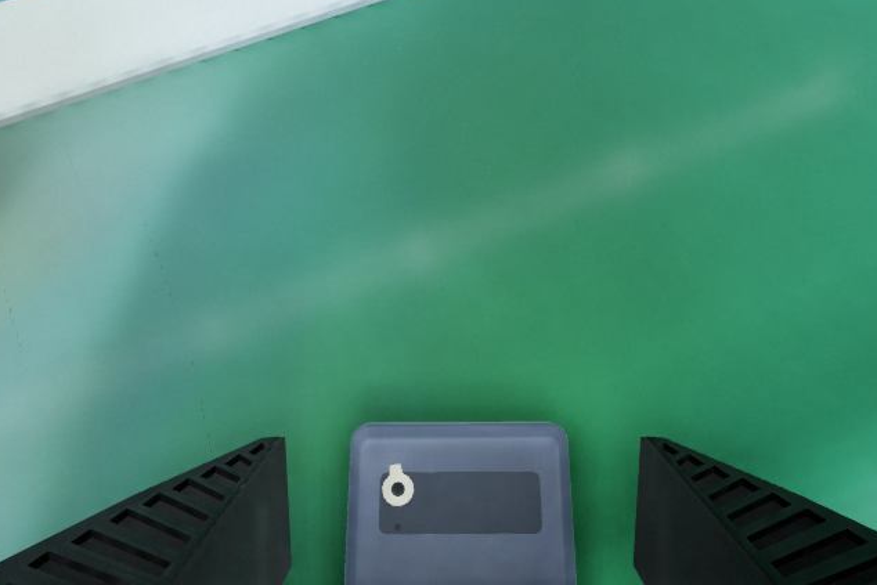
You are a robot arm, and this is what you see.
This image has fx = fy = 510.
Measured from the fingertips, point (457, 260) is 5.4 cm away.
Measured from the fingertips, point (414, 251) is 5.8 cm away.
